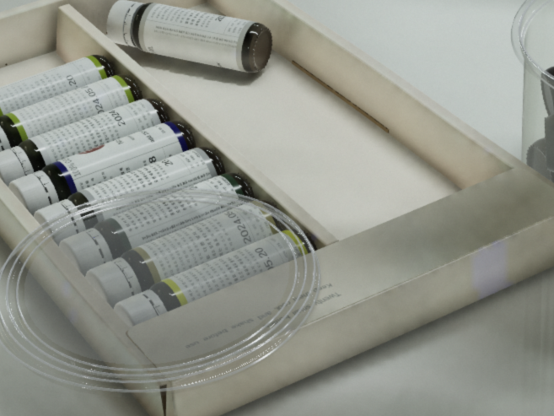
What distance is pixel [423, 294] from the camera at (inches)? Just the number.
23.4
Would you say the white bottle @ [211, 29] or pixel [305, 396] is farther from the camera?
white bottle @ [211, 29]
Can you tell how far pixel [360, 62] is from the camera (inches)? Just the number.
28.3
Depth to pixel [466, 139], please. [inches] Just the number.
26.1
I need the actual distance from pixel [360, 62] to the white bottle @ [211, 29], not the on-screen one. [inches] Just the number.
3.1
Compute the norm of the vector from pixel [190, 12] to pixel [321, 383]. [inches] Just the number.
9.8
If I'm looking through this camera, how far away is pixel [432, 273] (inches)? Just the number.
23.2
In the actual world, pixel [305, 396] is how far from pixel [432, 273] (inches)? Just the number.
2.5
